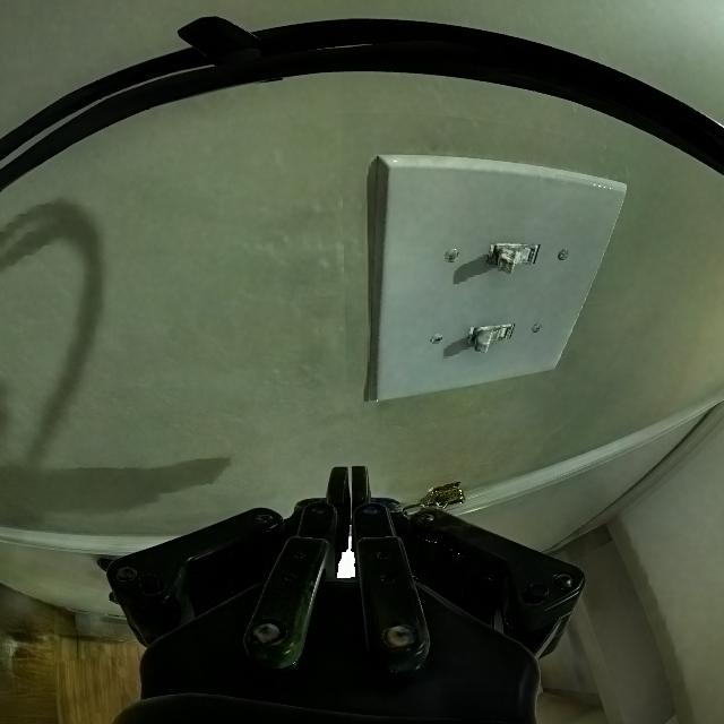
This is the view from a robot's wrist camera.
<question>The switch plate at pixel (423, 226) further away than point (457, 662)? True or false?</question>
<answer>True.</answer>
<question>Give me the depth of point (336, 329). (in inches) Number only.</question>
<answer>6.1</answer>
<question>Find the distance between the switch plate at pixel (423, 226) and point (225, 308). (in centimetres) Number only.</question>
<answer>8.4</answer>
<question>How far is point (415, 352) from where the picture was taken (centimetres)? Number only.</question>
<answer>17.1</answer>
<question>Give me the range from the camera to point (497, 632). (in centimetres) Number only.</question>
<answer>5.6</answer>
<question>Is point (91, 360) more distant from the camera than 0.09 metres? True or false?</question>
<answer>True.</answer>
